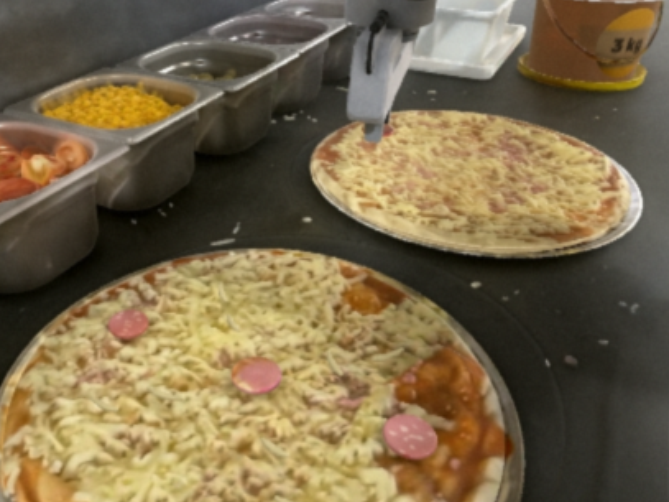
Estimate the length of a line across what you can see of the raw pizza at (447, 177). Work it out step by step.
Physical span ~ 32.6 cm
Edges: (313, 158), (629, 203)
Apparent span = sqrt((629 - 313)**2 + (203 - 158)**2) = 319 px
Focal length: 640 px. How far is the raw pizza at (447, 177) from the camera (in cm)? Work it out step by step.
Depth = focal length * physical span / apparent span = 640 * 32.6 / 319 = 65.4 cm
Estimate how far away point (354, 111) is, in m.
0.59
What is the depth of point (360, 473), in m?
0.37
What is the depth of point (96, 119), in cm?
71.0
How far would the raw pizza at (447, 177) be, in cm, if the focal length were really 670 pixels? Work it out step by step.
Depth = focal length * physical span / apparent span = 670 * 32.6 / 319 = 68.5 cm
